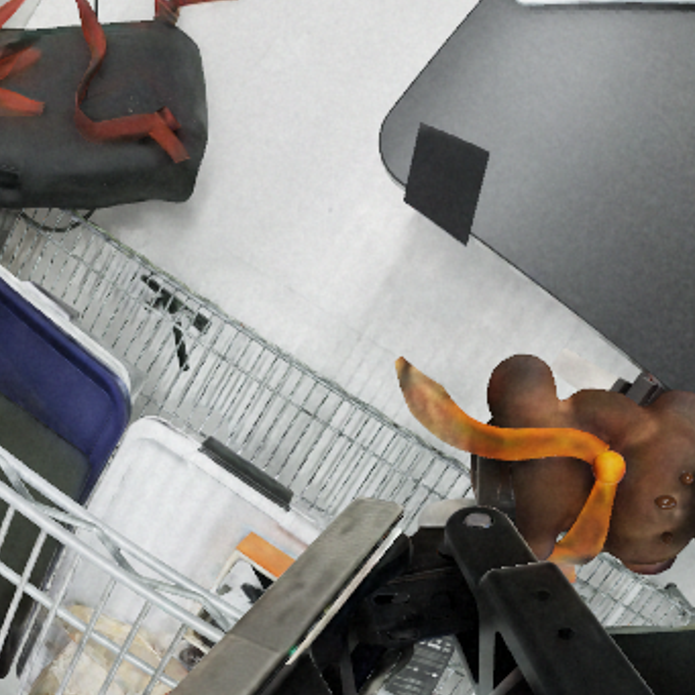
Of the two, the plush toy located at (594, 445) and the surface at (233, 492), the one nearest the camera is the plush toy located at (594, 445).
Between the surface at (689, 276) and the rucksack located at (56, 133), the one that comes first in depth is the surface at (689, 276).
The surface at (459, 396) appears at a camera distance of 1.00m.
